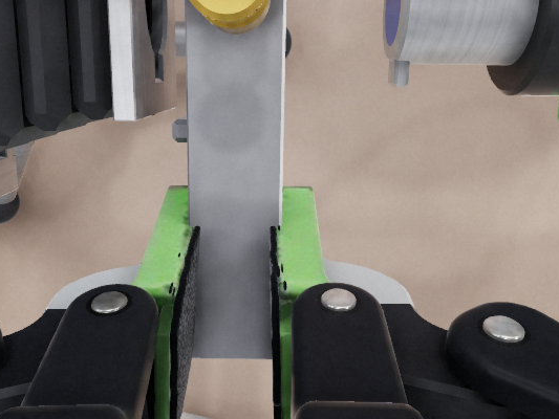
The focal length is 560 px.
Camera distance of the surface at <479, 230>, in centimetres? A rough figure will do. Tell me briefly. Seen from the camera, the surface at <479, 230> lies at a depth of 28 cm.
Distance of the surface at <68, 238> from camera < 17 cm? nope
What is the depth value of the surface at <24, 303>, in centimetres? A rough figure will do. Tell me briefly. The distance from the camera to the surface at <24, 303> is 29 cm.
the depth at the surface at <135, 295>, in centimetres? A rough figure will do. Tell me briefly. From the lens, the surface at <135, 295> is about 7 cm away.
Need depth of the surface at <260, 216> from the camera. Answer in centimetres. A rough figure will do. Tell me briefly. The surface at <260, 216> has a depth from the camera of 10 cm.
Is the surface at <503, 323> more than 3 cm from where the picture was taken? yep
